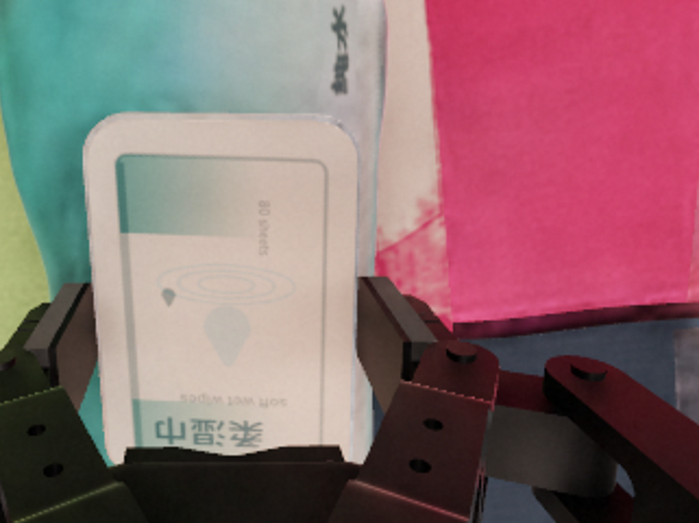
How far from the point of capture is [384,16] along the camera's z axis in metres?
0.143

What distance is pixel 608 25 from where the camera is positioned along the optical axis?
183 millimetres

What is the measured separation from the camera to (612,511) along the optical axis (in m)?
0.113

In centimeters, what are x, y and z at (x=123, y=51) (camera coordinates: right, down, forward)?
(-5.3, -5.0, 12.3)

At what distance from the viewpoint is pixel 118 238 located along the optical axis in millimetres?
133

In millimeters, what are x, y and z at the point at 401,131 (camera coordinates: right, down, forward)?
(12, -40, 179)

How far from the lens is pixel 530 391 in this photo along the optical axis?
0.116 meters

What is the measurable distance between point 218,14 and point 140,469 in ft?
0.318

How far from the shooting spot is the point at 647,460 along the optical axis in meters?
0.094

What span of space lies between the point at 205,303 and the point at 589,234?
0.403 ft

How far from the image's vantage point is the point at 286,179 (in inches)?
5.41

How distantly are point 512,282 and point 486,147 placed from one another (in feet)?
0.146

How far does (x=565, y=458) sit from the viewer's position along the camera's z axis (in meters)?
0.112

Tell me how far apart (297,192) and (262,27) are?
0.129 ft

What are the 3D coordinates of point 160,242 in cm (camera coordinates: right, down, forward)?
(-4.7, -0.5, 13.6)

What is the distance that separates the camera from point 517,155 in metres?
0.191
